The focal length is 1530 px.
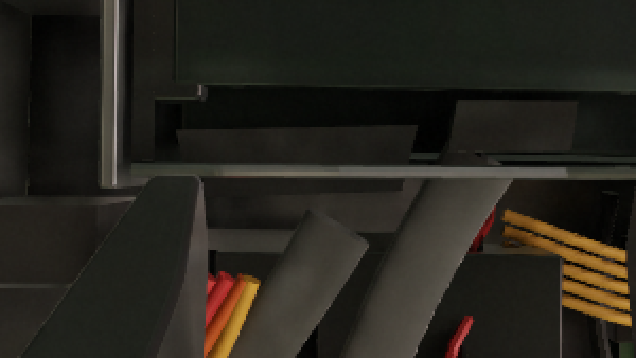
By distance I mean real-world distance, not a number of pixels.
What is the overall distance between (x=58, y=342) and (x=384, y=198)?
21.4 cm

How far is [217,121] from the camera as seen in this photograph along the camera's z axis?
17.5 cm

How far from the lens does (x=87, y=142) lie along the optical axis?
0.320 m

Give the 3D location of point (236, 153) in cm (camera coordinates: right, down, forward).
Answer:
(-0.9, -0.3, 16.8)

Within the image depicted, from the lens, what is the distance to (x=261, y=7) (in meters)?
0.170

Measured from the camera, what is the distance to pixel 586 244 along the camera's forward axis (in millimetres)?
255

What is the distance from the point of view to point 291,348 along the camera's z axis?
0.184 meters

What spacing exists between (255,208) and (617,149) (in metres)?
0.154

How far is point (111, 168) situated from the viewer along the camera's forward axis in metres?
0.164

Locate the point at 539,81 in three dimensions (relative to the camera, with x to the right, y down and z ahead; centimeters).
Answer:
(2.5, -1.1, 16.9)

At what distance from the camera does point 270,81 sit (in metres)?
0.170

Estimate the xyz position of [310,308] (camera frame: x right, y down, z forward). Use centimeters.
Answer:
(-0.1, 1.5, 18.1)

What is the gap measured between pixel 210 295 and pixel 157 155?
1.9 centimetres

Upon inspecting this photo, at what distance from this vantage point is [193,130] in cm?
16.8

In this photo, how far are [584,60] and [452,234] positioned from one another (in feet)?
0.081

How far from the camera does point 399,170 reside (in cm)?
16.4
